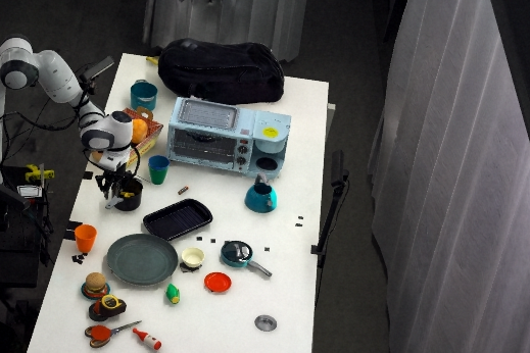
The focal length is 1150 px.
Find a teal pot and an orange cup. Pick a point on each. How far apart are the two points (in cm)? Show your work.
Teal pot: pixel (139, 93), depth ≈ 479.5 cm
Orange cup: pixel (83, 232), depth ≈ 408.2 cm
Difference across the image ≈ 56.1 cm
Depth difference = 479.5 - 408.2 = 71.3 cm
Straight-line distance = √(difference across the image² + depth difference²) = √(56.1² + 71.3²) = 90.7 cm
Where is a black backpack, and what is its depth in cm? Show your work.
Pixel: (248, 63)
Opposite edges: (158, 68), (283, 76)
Apparent size = √((283 - 158)² + (76 - 68)²) = 125 px
Physical size ≈ 54.0 cm
Distance from the camera = focal length × physical size / apparent size = 1150 × 54.0 / 125 = 496.8 cm
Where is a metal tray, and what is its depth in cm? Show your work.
Pixel: (188, 112)
Opposite edges: (179, 108), (237, 119)
Apparent size = √((237 - 179)² + (119 - 108)²) = 59 px
Physical size ≈ 22.7 cm
Distance from the camera = focal length × physical size / apparent size = 1150 × 22.7 / 59 = 442.5 cm
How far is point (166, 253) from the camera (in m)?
4.090
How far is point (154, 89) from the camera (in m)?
4.761
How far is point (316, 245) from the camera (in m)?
4.214
